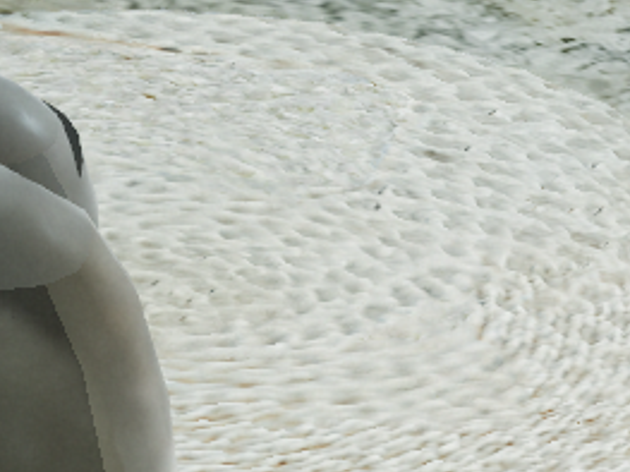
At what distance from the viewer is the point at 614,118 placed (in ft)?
6.227

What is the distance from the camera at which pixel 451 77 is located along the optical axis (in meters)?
1.920

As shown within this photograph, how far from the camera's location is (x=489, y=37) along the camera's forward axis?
1.955m

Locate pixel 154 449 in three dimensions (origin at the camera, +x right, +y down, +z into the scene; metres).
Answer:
(-0.022, 0.029, 0.827)

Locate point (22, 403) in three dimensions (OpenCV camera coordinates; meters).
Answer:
(-0.039, 0.022, 0.813)

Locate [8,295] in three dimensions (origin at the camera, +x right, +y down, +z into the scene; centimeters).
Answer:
(-4.1, 0.8, 81.1)

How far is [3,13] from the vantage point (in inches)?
77.04

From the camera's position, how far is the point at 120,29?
1940 mm

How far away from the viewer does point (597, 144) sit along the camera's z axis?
6.174 ft

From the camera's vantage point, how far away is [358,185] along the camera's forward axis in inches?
72.89

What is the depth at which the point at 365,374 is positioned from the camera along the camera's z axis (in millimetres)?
1749

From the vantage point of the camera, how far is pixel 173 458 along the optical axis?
840mm
